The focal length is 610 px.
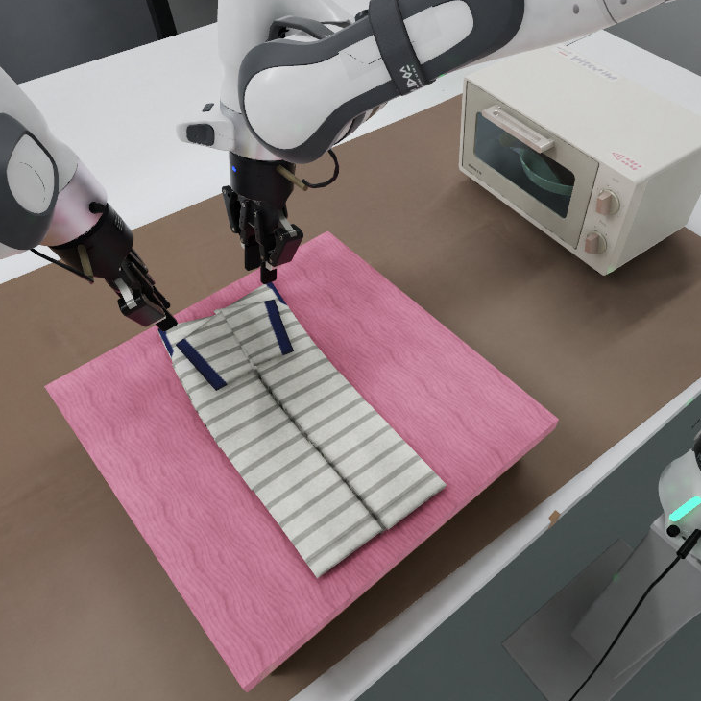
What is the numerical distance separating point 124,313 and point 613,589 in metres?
0.917

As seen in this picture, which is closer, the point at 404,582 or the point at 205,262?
the point at 404,582

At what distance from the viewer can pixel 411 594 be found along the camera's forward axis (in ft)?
2.213

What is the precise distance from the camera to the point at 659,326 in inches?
35.21

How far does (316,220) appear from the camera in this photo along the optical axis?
1.103m

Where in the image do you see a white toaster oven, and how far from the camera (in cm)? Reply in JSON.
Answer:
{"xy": [591, 137], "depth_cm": 86.9}

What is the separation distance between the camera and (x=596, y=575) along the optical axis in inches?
53.75

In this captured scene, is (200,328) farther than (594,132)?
No

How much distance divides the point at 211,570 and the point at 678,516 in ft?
1.962

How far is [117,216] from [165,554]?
0.355m

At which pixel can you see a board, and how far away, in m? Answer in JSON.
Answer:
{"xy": [187, 472], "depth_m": 0.689}

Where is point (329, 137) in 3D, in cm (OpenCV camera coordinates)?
(-1.6, -18.4, 54.4)

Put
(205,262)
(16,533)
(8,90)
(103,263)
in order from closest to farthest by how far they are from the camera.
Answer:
(8,90)
(103,263)
(16,533)
(205,262)

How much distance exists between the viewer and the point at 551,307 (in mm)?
934

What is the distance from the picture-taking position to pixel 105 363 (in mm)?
799

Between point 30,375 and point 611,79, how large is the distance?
0.994 metres

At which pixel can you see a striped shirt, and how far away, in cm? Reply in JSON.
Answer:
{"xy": [245, 357], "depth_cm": 77.1}

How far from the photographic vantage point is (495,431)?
69.1cm

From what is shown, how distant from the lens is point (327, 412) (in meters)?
0.715

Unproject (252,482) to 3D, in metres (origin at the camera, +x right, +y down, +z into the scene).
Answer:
(-0.105, 0.144, 0.665)
